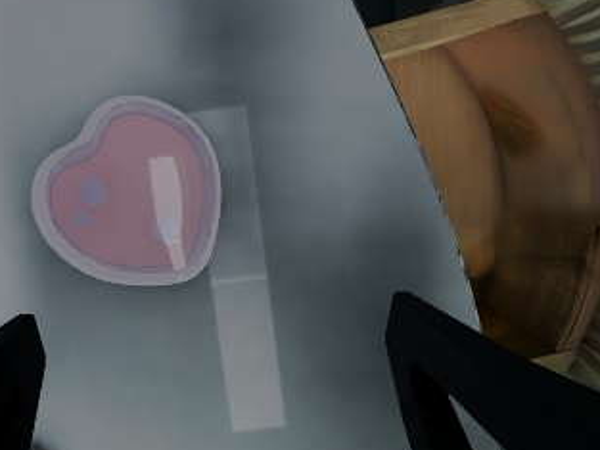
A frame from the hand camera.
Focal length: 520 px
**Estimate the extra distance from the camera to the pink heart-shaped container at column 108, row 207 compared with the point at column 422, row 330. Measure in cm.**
4.2 centimeters.

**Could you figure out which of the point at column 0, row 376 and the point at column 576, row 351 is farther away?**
The point at column 576, row 351.

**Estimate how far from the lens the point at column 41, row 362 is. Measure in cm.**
10.5 centimeters.

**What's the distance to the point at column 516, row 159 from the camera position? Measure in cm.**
39.7 centimeters.

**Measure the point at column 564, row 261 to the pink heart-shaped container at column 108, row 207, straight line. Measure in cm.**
31.0 centimeters.

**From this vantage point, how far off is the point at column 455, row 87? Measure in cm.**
40.6 centimeters.

